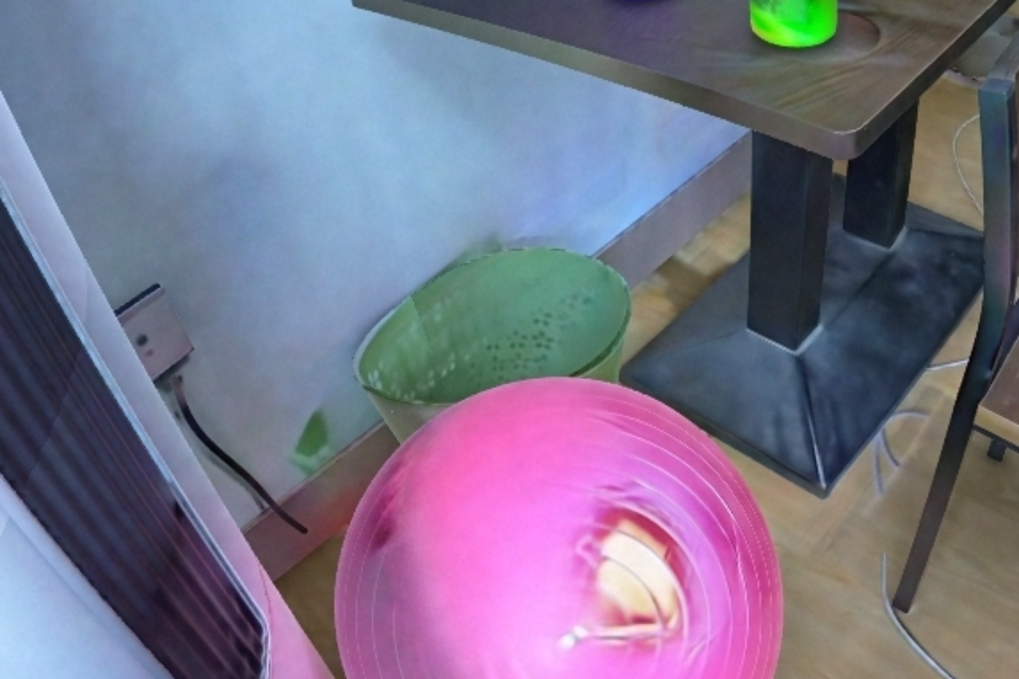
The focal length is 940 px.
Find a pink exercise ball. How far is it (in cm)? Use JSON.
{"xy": [553, 628], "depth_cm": 75.2}
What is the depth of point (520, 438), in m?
0.854
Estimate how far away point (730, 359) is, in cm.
140.7
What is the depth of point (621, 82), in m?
0.728
